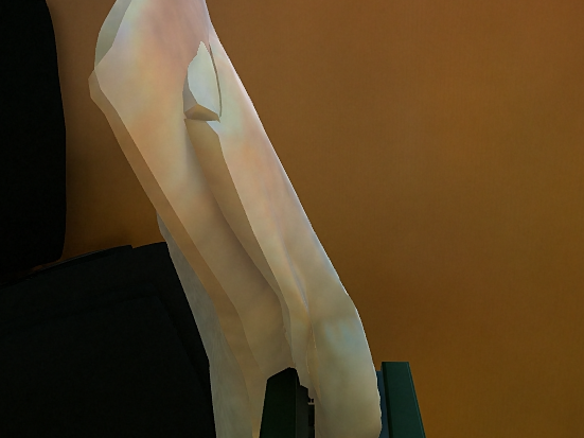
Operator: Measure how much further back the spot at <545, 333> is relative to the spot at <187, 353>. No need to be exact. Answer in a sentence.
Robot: Along the optical axis, the spot at <545, 333> is offset behind the spot at <187, 353> by 0.26 m.
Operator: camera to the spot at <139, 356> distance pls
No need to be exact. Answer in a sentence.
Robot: From where the picture was taken, the spot at <139, 356> is about 0.32 m away.
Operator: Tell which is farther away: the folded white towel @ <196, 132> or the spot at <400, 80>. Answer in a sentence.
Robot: Of the folded white towel @ <196, 132> and the spot at <400, 80>, the one sitting further away is the spot at <400, 80>.
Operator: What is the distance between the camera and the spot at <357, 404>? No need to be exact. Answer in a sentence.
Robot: The camera's distance to the spot at <357, 404> comes out to 0.10 m.
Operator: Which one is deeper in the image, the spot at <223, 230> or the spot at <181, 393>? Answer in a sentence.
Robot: Between the spot at <223, 230> and the spot at <181, 393>, the one that lies farther from the camera is the spot at <181, 393>.
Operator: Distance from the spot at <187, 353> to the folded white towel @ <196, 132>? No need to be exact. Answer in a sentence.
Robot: Measured in 3D, the distance from the folded white towel @ <196, 132> to the spot at <187, 353> is 0.26 m.
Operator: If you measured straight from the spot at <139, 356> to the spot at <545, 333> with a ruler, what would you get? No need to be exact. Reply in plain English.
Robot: Straight-line distance, the spot at <139, 356> to the spot at <545, 333>: 0.41 m.
